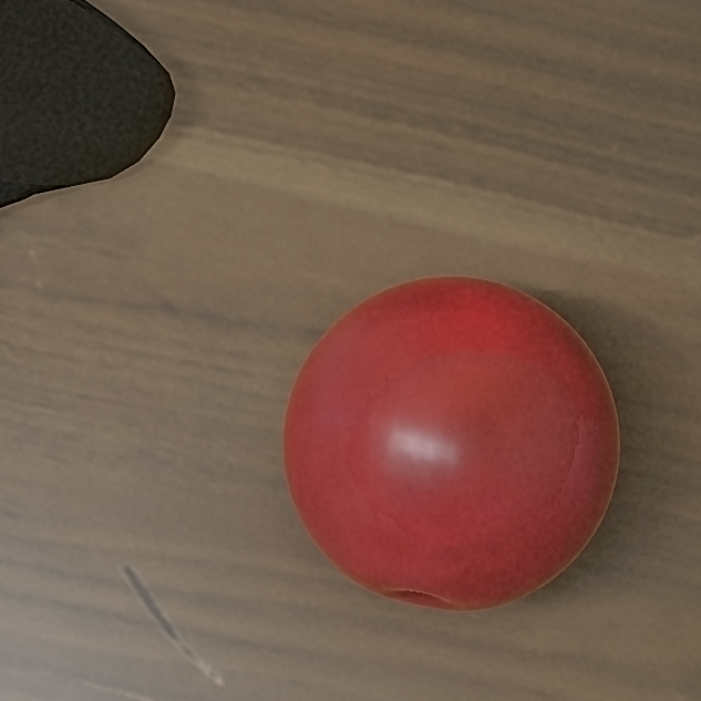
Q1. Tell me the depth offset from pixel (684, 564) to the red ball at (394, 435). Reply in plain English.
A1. My estimate is -0.071 metres.

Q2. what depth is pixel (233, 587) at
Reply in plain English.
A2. That's 0.448 metres.

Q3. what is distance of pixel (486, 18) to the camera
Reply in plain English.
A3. Estimated at 0.476 metres.

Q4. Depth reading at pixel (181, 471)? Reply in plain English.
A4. Pixel (181, 471) sits about 0.453 metres away.

